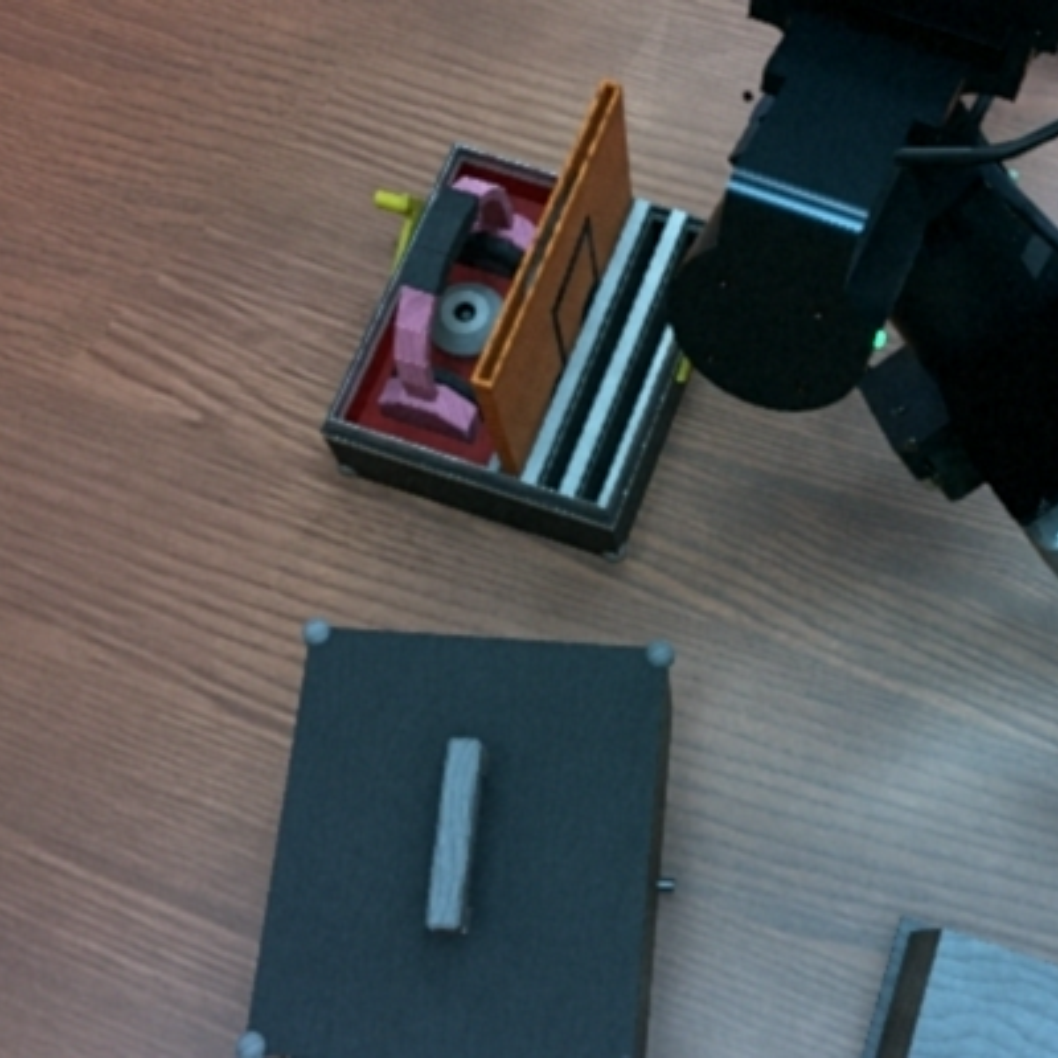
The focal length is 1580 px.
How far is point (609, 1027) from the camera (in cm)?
57.0
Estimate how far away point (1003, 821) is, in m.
0.703
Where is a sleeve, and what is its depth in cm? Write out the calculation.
Location: (548, 305)
Opposite edges: (491, 439), (624, 119)
Size in pixels = sqrt((624 - 491)^2 + (439 - 119)^2) = 347 px
True size ≈ 15.0 cm
Depth = focal length * true size / size in pixels = 1580 * 15.0 / 347 = 68.3 cm
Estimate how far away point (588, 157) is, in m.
0.644
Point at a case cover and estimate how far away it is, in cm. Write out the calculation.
Location: (440, 911)
Opposite edges: (277, 838), (660, 861)
Size in pixels = sqrt((660 - 277)^2 + (861 - 838)^2) = 384 px
True size ≈ 14.4 cm
Depth = focal length * true size / size in pixels = 1580 * 14.4 / 384 = 59.2 cm
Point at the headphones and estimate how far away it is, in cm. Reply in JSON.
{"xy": [445, 231], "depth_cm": 66.9}
